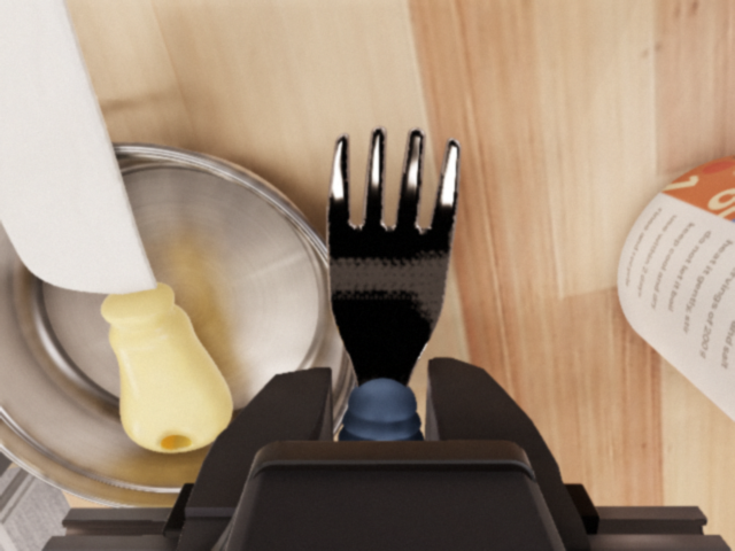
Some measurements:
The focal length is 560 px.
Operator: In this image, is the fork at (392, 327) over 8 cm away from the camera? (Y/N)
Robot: Y
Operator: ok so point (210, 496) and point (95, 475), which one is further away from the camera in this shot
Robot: Point (95, 475)
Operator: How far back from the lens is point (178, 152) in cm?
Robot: 11.4 cm
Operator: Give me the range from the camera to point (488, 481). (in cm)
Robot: 5.2 cm
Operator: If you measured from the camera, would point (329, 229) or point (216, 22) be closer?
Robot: Point (329, 229)
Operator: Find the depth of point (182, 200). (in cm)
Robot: 14.7 cm
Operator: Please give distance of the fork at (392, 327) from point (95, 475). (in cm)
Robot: 9.4 cm
